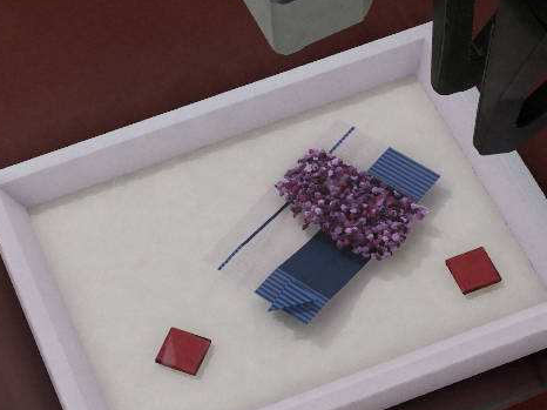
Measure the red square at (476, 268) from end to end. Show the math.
Real span ~ 1.5 cm
Opposite edges: (453, 277), (492, 263)
Span in the image = sqrt((492 - 453)**2 + (277 - 263)**2) = 41 px
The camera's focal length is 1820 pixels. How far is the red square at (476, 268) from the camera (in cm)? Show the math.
Distance = focal length * real span / span in the image = 1820 * 1.5 / 41 = 66.6 cm
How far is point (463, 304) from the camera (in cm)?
62.1
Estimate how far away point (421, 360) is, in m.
0.598
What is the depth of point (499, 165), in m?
0.643
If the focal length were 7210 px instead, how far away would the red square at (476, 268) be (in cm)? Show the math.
Distance = focal length * real span / span in the image = 7210 * 1.5 / 41 = 263.8 cm
